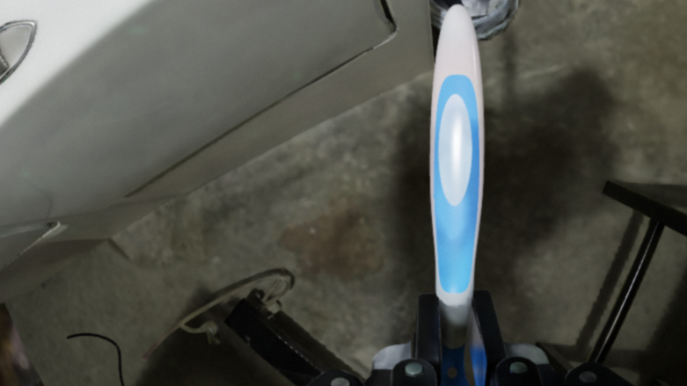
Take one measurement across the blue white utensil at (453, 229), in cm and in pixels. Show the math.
Physical size ≈ 1.4 cm
Edge pixels: (433, 229), (479, 229)
Apparent size = 479 − 433 = 46 px
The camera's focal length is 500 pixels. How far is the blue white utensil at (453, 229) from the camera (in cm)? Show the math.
Distance = focal length × physical size / apparent size = 500 × 1.4 / 46 = 15.2 cm
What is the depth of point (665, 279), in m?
1.099
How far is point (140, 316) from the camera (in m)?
1.171
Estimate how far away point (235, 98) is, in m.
0.601
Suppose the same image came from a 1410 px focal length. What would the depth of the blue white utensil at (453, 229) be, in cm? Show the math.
Distance = focal length × physical size / apparent size = 1410 × 1.4 / 46 = 42.9 cm
